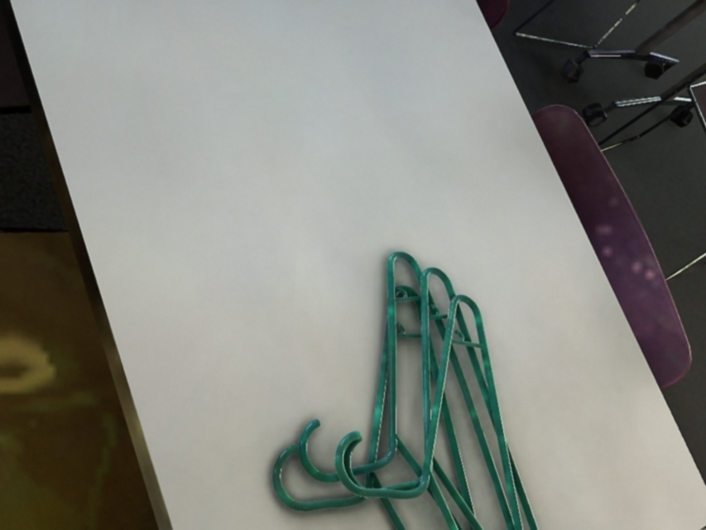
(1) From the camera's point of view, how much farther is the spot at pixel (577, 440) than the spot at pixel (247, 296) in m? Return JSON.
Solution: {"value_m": 0.182}
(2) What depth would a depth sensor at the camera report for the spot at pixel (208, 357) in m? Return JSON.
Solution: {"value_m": 0.808}
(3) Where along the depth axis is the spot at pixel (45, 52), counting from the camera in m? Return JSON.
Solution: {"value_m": 0.855}
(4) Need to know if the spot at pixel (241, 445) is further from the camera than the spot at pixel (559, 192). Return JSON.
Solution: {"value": false}
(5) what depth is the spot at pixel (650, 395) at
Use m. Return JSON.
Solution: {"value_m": 1.168}
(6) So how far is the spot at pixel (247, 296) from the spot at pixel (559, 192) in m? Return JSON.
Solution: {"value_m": 0.584}
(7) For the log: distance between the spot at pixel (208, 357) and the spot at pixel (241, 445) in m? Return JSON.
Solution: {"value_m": 0.088}
